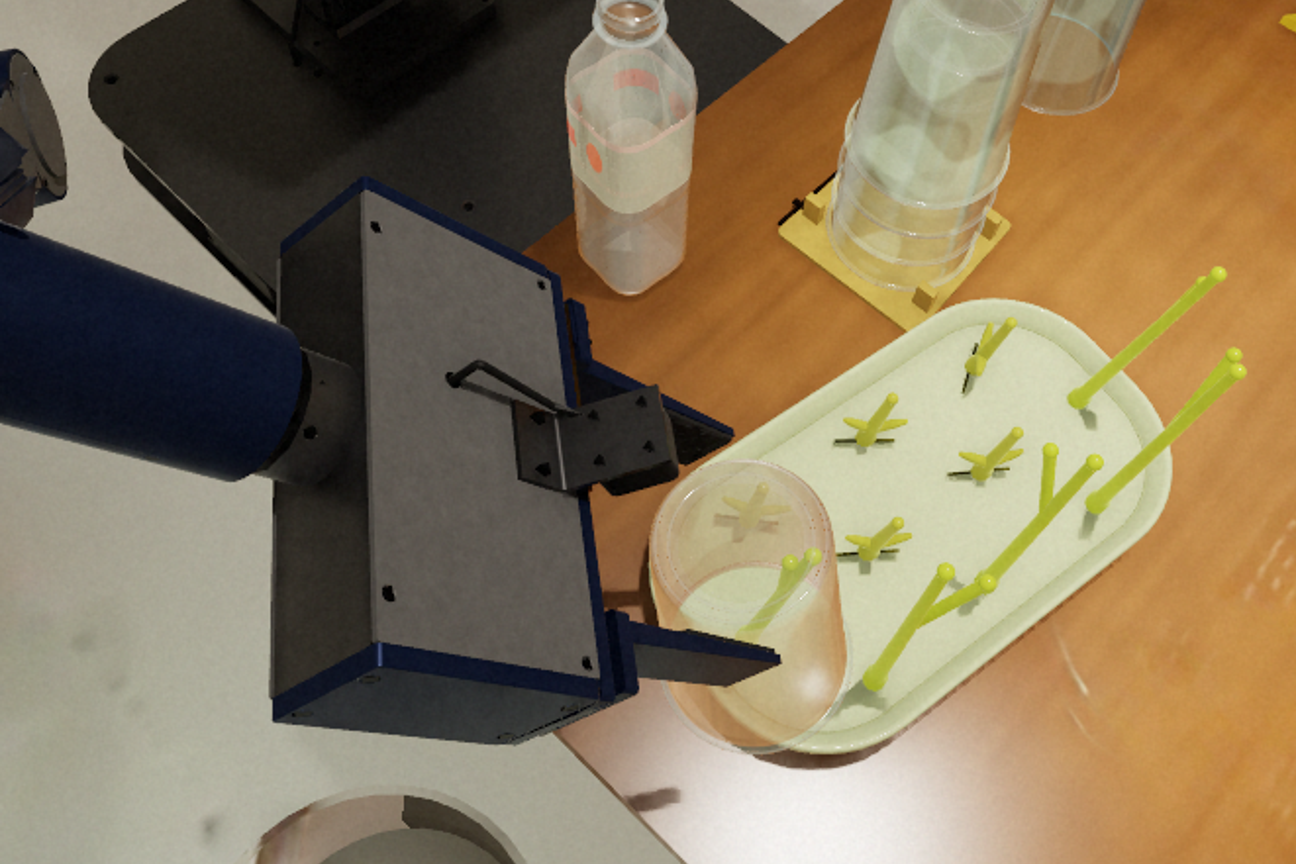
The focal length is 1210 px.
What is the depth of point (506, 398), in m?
0.370
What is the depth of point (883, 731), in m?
0.584
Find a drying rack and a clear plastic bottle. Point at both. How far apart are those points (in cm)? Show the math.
Drying rack: at (1053, 435), depth ≈ 67.8 cm
Clear plastic bottle: at (632, 210), depth ≈ 64.3 cm
Gap across the image ≈ 26.3 cm
Depth gap = 67.8 − 64.3 = 3.5 cm
Distance = √(gap across the image² + depth gap²) = √(26.3² + 3.5²) = 26.5 cm
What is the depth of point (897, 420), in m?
0.644
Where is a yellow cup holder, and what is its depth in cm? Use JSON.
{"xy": [928, 298], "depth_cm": 72.2}
